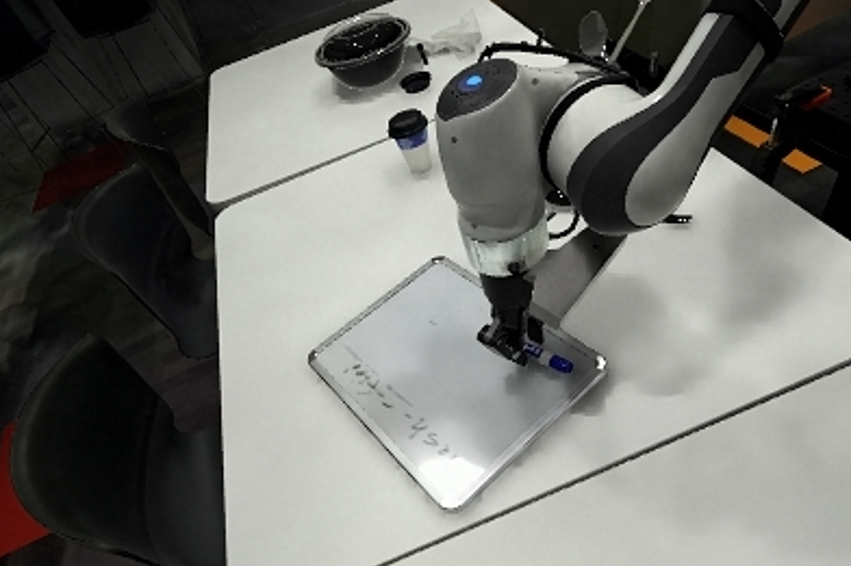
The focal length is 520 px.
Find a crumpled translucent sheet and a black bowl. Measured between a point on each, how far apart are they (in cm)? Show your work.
Crumpled translucent sheet: pixel (452, 35), depth ~ 142.2 cm
Black bowl: pixel (359, 76), depth ~ 131.0 cm
Difference across the image ~ 29.5 cm
Depth difference = 142.2 - 131.0 = 11.2 cm
Total distance = sqrt(difference across the image**2 + depth difference**2) = sqrt(29.5**2 + 11.2**2) = 31.6 cm
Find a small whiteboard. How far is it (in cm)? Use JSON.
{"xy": [402, 369], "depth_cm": 73.4}
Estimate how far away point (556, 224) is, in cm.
86.0
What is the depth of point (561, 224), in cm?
85.7
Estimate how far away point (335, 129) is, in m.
1.269
